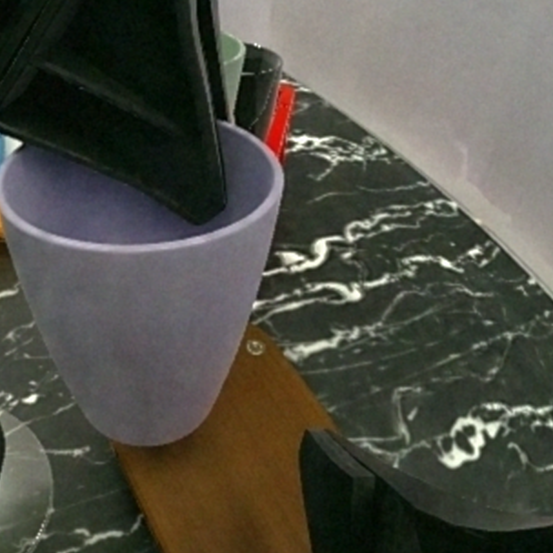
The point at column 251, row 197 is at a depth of 159 mm.
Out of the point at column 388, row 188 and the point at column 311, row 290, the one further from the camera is the point at column 388, row 188.
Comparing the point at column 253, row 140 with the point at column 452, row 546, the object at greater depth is the point at column 253, row 140.
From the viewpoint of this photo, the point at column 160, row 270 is 110 mm away.
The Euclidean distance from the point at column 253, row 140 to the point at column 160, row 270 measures 60 mm.
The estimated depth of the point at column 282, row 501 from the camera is 208 mm.
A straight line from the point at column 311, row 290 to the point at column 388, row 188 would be 168 mm long.
